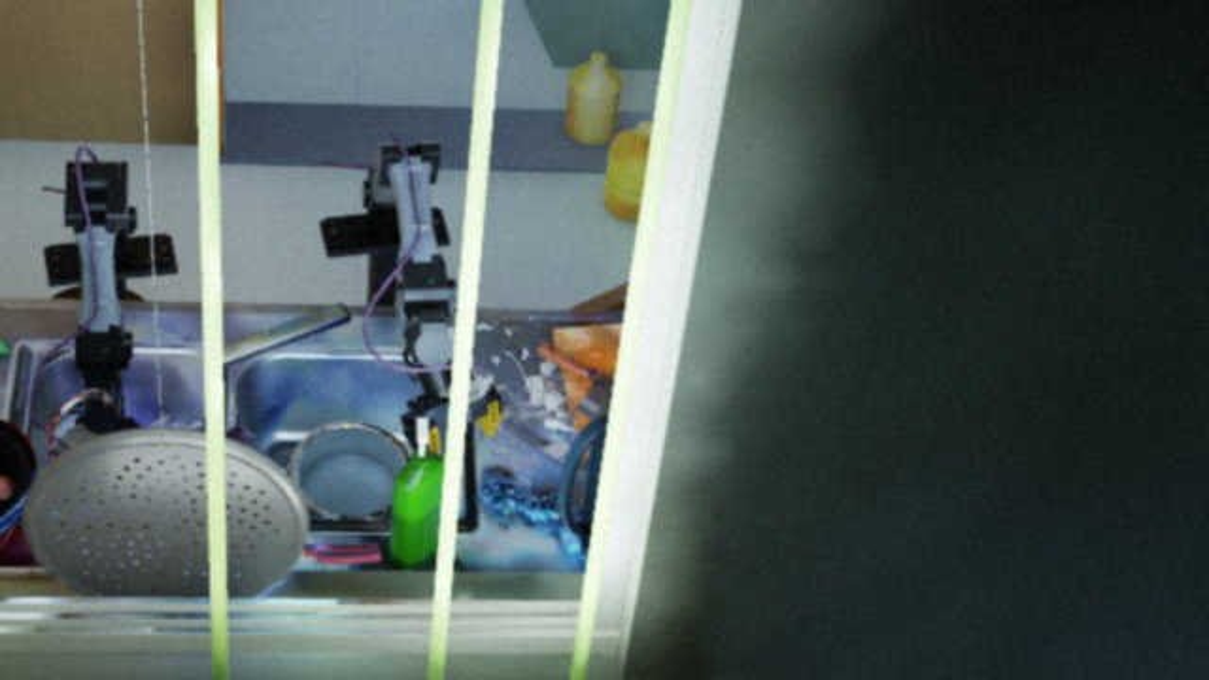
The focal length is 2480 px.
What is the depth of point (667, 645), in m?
3.43
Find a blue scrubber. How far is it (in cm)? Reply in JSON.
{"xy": [503, 497], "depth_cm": 380.3}
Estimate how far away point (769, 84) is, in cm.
269.6
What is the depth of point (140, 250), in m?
4.10
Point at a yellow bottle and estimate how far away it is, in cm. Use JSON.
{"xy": [592, 99], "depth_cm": 550.4}
